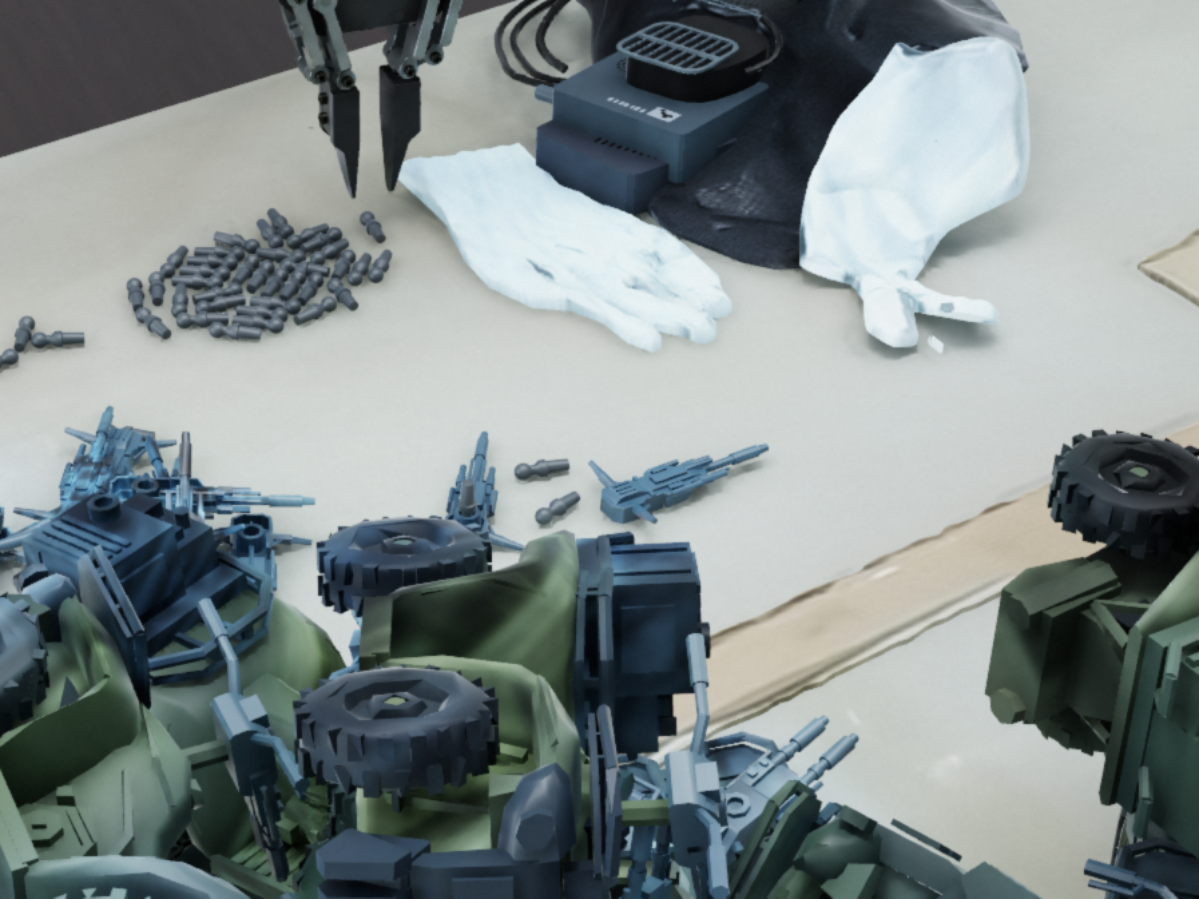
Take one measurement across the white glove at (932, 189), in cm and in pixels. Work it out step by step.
Actual size ≈ 8.9 cm
Edges: (814, 166), (1002, 203)
Size in the image = √((1002 - 814)² + (203 - 166)²) = 192 px
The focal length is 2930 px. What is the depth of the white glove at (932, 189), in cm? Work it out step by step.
Distance = focal length × actual size / size in the image = 2930 × 8.9 / 192 = 135.8 cm
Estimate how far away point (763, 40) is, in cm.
140.3
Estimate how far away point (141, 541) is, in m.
0.88
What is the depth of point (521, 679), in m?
0.67
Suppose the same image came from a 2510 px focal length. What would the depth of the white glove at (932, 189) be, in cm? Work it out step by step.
Distance = focal length × actual size / size in the image = 2510 × 8.9 / 192 = 116.3 cm
